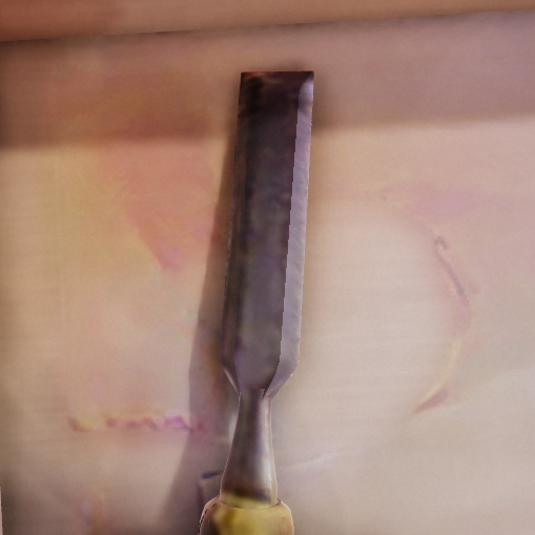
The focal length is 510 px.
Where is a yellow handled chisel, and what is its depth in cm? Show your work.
Pixel: (263, 171)
Opposite edges: (221, 327), (300, 330)
Apparent size = sqrt((300 - 221)**2 + (330 - 327)**2) = 79 px
True size ~ 2.3 cm
Depth = focal length * true size / apparent size = 510 * 2.3 / 79 = 14.8 cm
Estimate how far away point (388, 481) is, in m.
0.158
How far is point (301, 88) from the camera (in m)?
0.155
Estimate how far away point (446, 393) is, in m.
0.159
